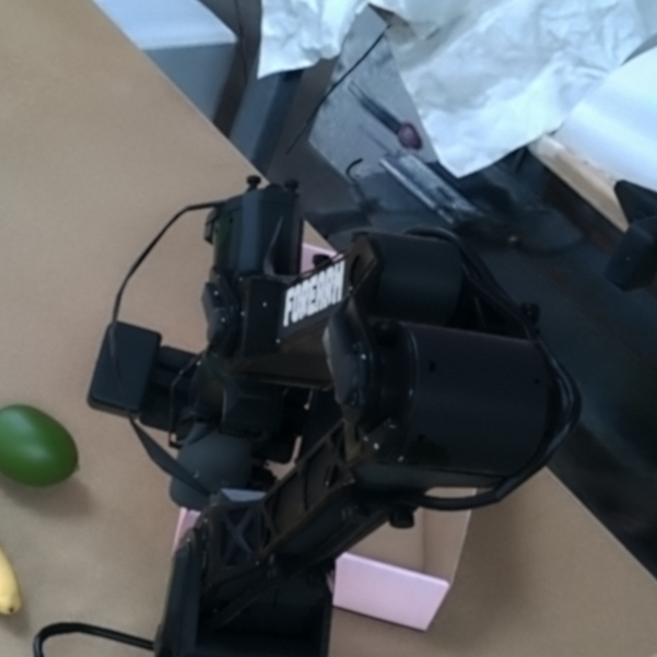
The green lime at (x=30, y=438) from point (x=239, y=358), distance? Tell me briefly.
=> The Euclidean distance from the green lime at (x=30, y=438) to point (x=239, y=358) measures 0.327m.
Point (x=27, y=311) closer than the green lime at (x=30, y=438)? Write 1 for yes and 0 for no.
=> 0
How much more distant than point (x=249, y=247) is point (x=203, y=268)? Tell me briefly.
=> The camera's distance to point (x=203, y=268) is greater than its distance to point (x=249, y=247) by 0.534m.
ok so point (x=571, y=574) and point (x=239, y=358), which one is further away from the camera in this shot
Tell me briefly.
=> Of point (x=571, y=574) and point (x=239, y=358), the camera is farther from point (x=571, y=574).
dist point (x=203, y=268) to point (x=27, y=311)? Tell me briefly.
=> The actual distance between point (x=203, y=268) and point (x=27, y=311) is close to 0.206m.
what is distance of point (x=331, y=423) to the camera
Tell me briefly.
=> The depth of point (x=331, y=423) is 0.975m.
